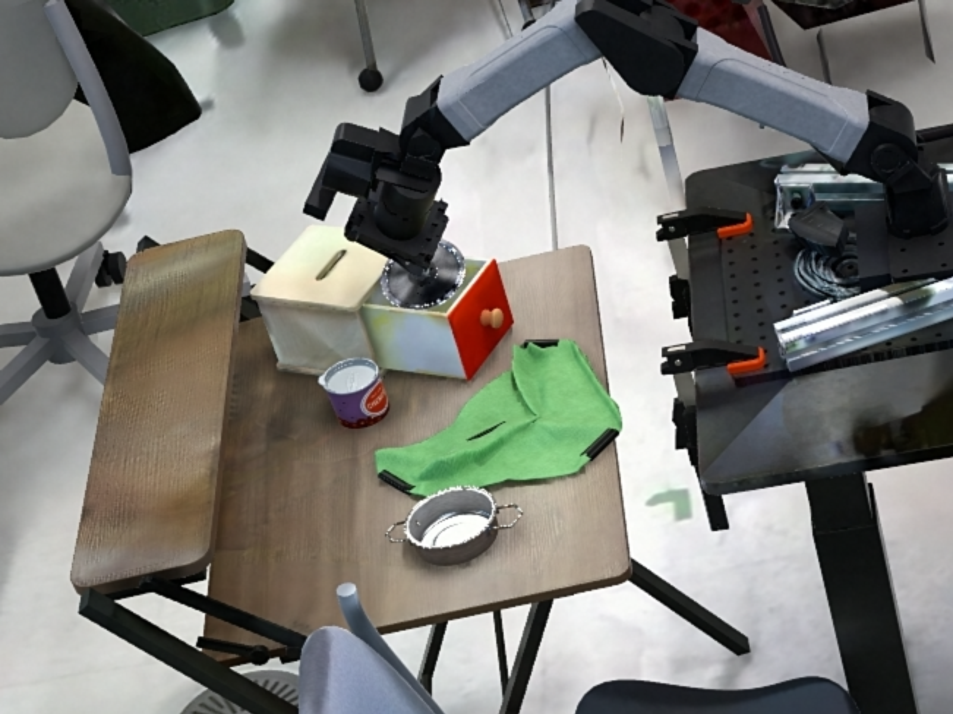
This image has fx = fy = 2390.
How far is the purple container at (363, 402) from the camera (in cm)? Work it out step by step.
True size: about 6.0 cm
Endpoints: (335, 413), (386, 395)
Apparent size = sqrt((386 - 335)^2 + (413 - 395)^2) = 54 px
Distance = focal length * true size / apparent size = 2390 * 6.0 / 54 = 265.6 cm
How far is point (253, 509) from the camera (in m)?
2.612
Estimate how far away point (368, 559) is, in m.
2.495
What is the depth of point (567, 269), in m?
2.853
